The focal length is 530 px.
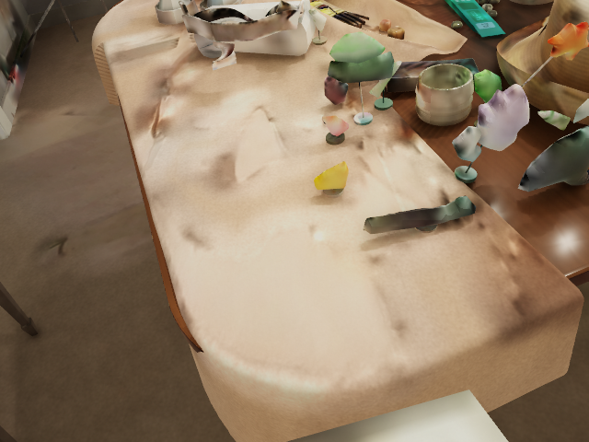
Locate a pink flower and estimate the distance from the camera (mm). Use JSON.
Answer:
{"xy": [338, 126], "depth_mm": 632}

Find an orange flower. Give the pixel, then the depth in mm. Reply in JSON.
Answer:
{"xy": [576, 41], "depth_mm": 458}

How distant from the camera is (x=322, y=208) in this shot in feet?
1.873

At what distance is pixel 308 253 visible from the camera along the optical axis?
1.732ft

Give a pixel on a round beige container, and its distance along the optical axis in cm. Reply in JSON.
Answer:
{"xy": [437, 100], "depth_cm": 62.0}

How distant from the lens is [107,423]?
4.219 ft

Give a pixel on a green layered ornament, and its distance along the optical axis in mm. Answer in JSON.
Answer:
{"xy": [364, 63], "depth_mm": 602}

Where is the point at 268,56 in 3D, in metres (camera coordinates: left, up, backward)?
(0.041, 0.259, -0.831)

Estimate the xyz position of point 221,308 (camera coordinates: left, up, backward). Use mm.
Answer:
(69, -82, -496)

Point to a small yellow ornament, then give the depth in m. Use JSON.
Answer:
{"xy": [329, 184], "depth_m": 0.568}

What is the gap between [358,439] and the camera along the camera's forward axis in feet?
0.260

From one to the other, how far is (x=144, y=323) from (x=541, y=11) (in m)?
1.208

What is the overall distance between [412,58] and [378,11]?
0.534 ft

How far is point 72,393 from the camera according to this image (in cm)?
135.8

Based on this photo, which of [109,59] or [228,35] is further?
[109,59]

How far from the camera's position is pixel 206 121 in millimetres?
726

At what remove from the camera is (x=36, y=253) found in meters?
1.748

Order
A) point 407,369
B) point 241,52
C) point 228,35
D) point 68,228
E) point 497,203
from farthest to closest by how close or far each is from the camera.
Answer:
point 68,228, point 241,52, point 228,35, point 497,203, point 407,369

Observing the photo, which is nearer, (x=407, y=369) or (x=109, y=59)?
(x=407, y=369)

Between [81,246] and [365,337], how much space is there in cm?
149.9

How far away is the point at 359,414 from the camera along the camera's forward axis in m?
0.441

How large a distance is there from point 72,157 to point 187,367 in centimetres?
116.2

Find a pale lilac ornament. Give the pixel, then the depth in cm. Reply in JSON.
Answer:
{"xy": [509, 112], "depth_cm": 50.0}
